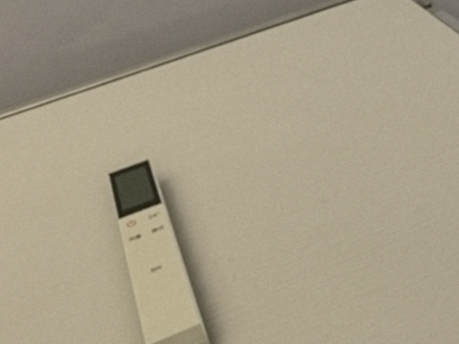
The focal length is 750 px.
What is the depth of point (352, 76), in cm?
57.1
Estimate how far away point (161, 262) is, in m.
0.400
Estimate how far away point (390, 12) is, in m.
0.650
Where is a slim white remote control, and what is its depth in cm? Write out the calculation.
Position in the image: (172, 306)
Edges: (128, 267), (179, 251)
Span in pixels = sqrt((179 - 128)^2 + (267 - 251)^2) = 53 px
Physical span: about 2.8 cm
Depth = focal length * physical span / span in pixels = 750 * 2.8 / 53 = 39.6 cm
